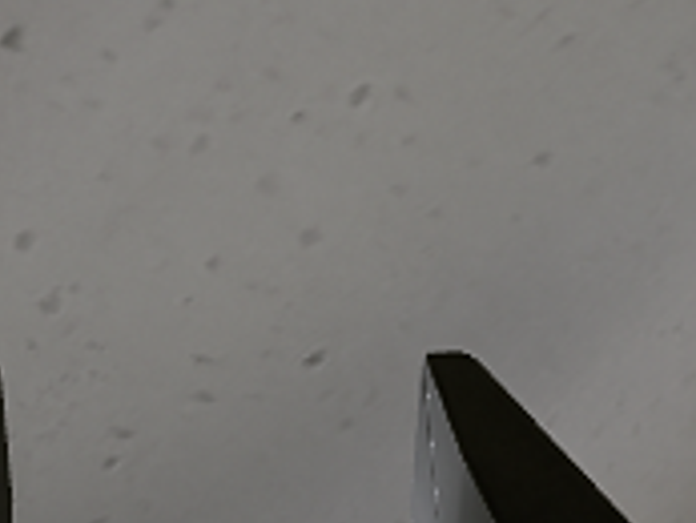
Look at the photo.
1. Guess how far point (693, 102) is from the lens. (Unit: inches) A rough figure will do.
Roughly 11 inches.
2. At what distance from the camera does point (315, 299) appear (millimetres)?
Roughly 261 millimetres from the viewpoint.
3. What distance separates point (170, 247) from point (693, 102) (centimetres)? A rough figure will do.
Best guess: 9 centimetres.
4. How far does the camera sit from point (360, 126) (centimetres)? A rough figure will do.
Close to 24 centimetres.
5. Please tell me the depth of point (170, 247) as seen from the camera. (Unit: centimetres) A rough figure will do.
That's 24 centimetres.
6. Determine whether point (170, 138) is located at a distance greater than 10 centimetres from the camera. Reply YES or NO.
YES.
